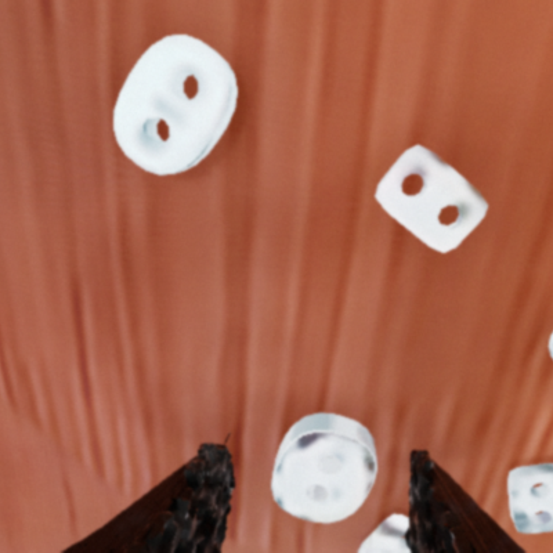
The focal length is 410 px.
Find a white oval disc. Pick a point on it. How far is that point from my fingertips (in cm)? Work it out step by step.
Where the fingertips would meet: pixel (318, 473), depth ≈ 9.0 cm
White oval disc: pixel (148, 87), depth ≈ 6.5 cm
Forward = object depth - fingertip depth = 6.5 - 9.0 = -2.5 cm
Right of the fingertips ≈ -2.6 cm
Down from the fingertips ≈ -7.2 cm
Straight-line distance = sqrt(forward^2 + right^2 + down^2) = sqrt((-2.5)^2 + (-2.6)^2 + (-7.2)^2) = 8.1 cm
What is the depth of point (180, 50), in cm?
6.3
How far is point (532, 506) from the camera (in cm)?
9.5
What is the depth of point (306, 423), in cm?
8.9
